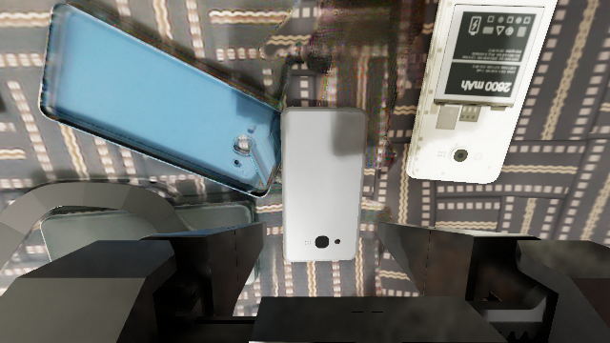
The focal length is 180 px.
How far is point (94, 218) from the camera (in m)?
0.150
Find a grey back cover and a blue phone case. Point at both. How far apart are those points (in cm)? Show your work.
Grey back cover: at (318, 180), depth ≈ 15.8 cm
Blue phone case: at (143, 93), depth ≈ 13.7 cm
Gap in the image plane ≈ 15.2 cm
Depth gap = 15.8 − 13.7 = 2.1 cm
Straight-line distance = √(gap in the image plane² + depth gap²) = √(15.2² + 2.1²) = 15.3 cm
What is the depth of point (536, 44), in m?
0.125
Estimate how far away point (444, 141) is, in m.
0.144
